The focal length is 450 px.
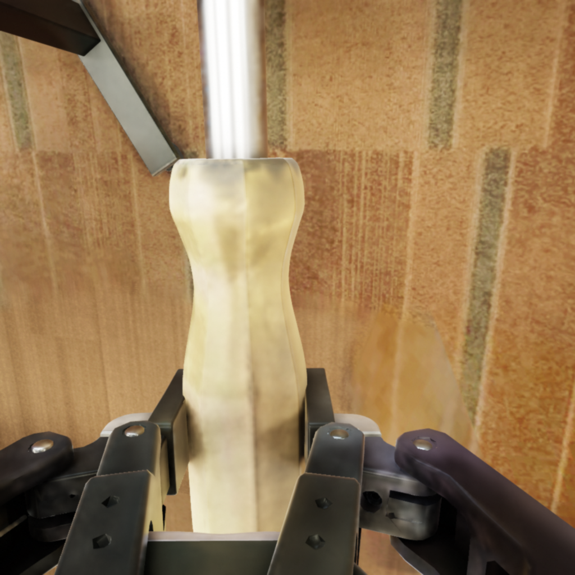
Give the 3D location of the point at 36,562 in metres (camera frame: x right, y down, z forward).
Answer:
(-0.054, 0.059, 0.097)

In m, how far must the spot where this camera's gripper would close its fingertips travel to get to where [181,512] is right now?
1.258

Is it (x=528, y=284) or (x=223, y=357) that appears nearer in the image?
(x=223, y=357)

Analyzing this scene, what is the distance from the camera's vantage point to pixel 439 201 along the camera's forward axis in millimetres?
868

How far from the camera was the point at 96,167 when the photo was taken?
1015 mm

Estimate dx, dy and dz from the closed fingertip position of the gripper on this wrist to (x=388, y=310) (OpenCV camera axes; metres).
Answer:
(0.223, 0.010, 0.795)

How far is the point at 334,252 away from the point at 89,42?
2.031 ft

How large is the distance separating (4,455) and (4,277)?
1.251m

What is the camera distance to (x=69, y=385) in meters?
1.206

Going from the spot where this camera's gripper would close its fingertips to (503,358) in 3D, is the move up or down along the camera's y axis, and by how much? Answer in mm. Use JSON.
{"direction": "down", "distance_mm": 107}

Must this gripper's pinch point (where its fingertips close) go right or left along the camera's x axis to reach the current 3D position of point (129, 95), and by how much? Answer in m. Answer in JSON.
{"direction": "left", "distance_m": 0.298}

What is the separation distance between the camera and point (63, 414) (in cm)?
123.9

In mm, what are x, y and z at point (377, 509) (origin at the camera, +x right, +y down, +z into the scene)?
(21, 51, 103)

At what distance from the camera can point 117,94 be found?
0.898 metres

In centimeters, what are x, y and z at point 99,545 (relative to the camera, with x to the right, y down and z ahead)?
(-2.9, 4.0, 7.0)

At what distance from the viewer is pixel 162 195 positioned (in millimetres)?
997

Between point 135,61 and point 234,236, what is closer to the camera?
point 234,236

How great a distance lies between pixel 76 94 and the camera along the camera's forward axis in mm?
979

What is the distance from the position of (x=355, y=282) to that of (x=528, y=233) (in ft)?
1.100

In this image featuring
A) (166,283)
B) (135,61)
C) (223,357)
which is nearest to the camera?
(223,357)

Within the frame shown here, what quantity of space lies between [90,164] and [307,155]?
49.5 cm

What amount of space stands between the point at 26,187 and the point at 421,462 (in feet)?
3.939

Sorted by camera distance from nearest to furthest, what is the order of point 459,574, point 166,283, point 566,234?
point 459,574 < point 566,234 < point 166,283

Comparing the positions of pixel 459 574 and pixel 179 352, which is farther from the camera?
pixel 179 352

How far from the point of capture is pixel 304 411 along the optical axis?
0.442 feet

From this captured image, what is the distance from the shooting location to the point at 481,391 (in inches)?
37.41

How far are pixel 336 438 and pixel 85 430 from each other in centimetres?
131.4
